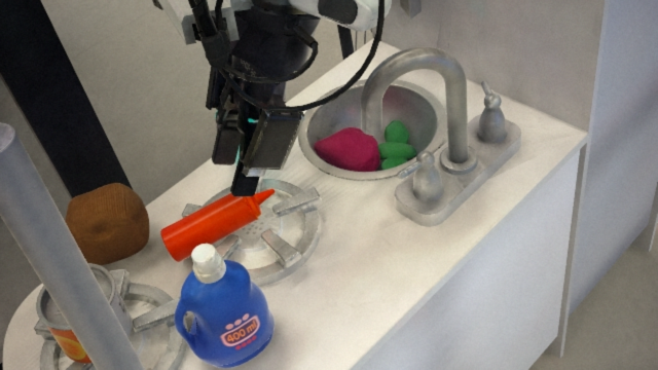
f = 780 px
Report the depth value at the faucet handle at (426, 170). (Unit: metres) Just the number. 0.725
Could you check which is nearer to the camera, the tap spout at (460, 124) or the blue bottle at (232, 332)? blue bottle
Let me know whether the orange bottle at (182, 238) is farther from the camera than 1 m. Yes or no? no
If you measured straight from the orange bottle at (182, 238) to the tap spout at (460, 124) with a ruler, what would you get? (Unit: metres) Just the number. 0.281
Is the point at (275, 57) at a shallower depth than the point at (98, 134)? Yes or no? yes
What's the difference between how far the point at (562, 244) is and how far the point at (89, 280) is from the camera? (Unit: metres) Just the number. 0.497
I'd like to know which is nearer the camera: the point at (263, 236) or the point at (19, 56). point at (263, 236)
